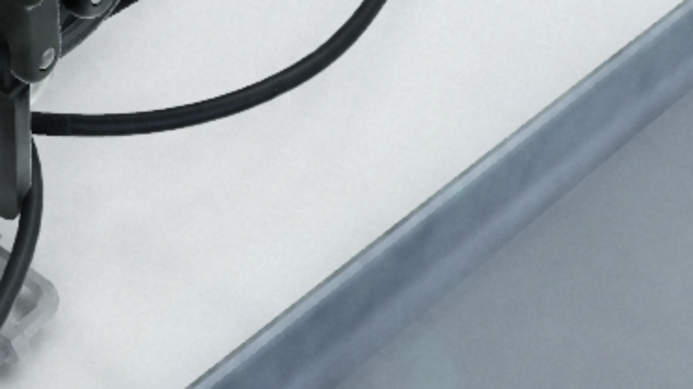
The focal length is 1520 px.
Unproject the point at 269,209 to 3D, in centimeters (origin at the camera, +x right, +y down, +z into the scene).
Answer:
(-1.9, 0.4, 37.2)

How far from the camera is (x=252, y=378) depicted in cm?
30.9

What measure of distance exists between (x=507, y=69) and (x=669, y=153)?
0.050 metres

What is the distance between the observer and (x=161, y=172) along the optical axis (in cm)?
37.6

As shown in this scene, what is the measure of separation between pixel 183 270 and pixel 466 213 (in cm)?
6.7

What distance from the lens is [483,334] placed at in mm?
350

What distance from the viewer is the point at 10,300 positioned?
1.034 ft

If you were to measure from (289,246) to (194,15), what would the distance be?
0.288ft

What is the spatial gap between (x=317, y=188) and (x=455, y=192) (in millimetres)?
46

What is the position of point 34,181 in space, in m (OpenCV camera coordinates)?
(-0.069, -0.003, 0.334)

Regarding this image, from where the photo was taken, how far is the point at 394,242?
1.095 feet

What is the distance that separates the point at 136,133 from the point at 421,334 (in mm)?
79

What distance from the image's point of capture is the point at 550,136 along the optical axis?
37.1 centimetres

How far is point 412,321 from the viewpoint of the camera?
349 mm

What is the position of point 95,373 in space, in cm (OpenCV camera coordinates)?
(-5.5, 3.9, 33.1)

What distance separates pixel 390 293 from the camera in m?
0.339

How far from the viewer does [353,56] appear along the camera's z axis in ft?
1.367
